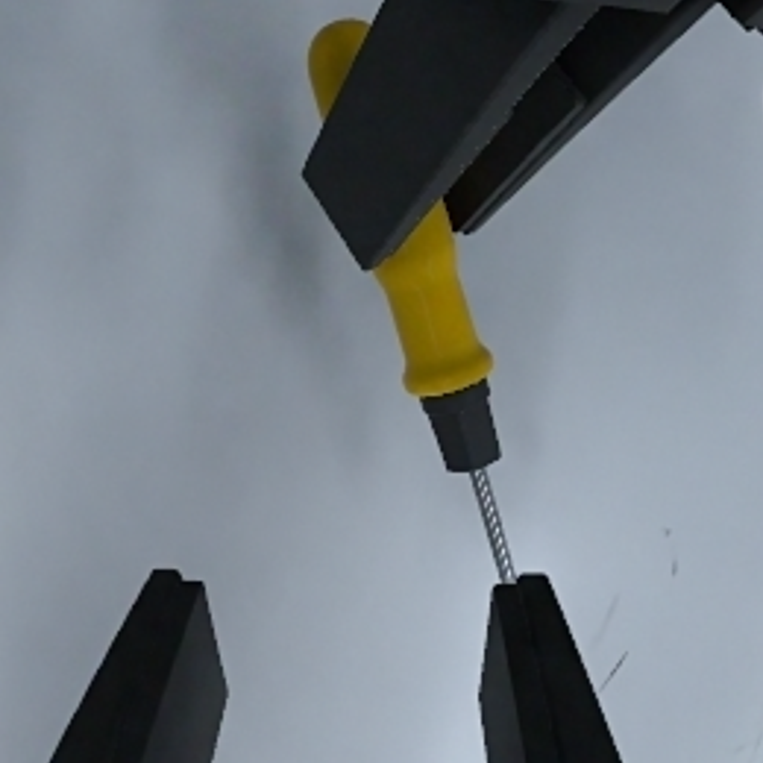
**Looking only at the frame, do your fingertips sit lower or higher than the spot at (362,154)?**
lower

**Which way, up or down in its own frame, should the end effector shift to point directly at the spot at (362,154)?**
up

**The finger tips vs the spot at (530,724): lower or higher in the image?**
higher

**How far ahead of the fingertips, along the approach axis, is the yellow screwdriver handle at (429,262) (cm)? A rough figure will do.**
approx. 6 cm

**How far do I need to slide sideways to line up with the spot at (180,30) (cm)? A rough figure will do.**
left: 5 cm

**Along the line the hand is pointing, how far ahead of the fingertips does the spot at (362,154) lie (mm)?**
approx. 46 mm

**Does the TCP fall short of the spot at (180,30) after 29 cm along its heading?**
nope

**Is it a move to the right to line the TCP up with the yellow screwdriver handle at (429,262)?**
yep

